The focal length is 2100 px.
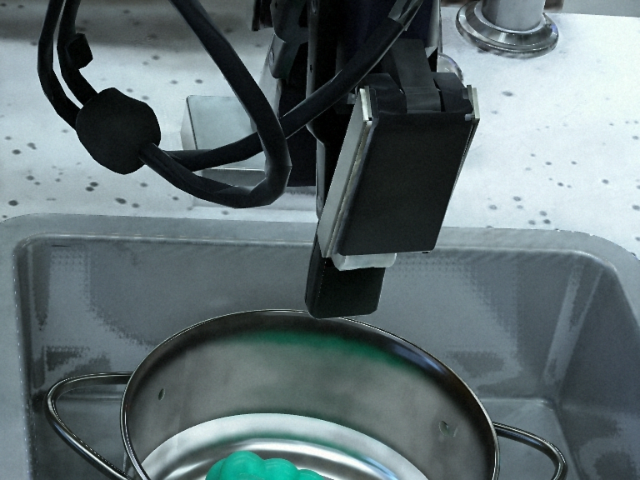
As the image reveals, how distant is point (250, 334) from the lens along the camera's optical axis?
0.76 metres

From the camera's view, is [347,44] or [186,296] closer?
[347,44]

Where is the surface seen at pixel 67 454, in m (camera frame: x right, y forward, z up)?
(-0.092, 0.768, -0.078)

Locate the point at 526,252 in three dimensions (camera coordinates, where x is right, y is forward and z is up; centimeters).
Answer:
(7.8, 79.9, -0.5)

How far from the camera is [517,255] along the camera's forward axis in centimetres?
79.9

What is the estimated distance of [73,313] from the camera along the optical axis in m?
0.78

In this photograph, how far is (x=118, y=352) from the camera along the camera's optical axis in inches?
31.02

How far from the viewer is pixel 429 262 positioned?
0.79m

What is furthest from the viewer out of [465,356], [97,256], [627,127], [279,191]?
[627,127]

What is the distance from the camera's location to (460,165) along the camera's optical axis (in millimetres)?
549

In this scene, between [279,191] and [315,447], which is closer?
[279,191]

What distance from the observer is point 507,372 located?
0.82 meters

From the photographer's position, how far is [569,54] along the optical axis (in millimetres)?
928

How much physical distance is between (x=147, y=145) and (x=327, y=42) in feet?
0.28

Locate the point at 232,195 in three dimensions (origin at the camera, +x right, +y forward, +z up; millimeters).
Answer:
(-20, 485, 10)

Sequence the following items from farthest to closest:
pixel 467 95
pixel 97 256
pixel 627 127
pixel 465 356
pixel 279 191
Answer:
pixel 627 127 → pixel 465 356 → pixel 97 256 → pixel 467 95 → pixel 279 191

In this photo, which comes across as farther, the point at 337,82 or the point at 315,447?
the point at 315,447

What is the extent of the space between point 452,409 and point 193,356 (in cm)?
9.4

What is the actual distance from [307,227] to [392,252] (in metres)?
0.21

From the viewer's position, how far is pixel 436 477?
76.0 cm

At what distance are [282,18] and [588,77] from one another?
33.0cm

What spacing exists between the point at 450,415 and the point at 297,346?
0.06 m

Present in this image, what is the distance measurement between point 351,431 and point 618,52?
0.822 ft
